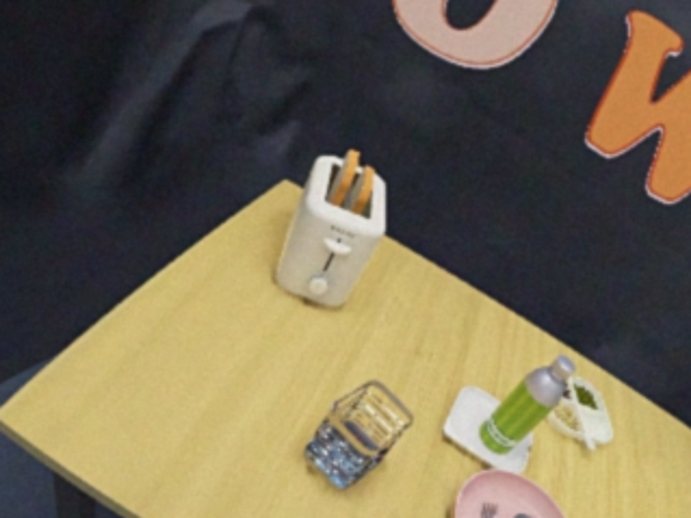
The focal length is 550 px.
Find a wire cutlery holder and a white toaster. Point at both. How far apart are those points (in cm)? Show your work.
Wire cutlery holder: pixel (313, 454), depth ≈ 66.1 cm
White toaster: pixel (323, 259), depth ≈ 81.0 cm
Offset across the image ≈ 25.9 cm
Depth offset = 81.0 − 66.1 = 14.9 cm
Straight-line distance = √(offset across the image² + depth offset²) = √(25.9² + 14.9²) = 29.9 cm
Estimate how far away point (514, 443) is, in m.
0.781
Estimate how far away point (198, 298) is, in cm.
77.1
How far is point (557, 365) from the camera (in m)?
0.705
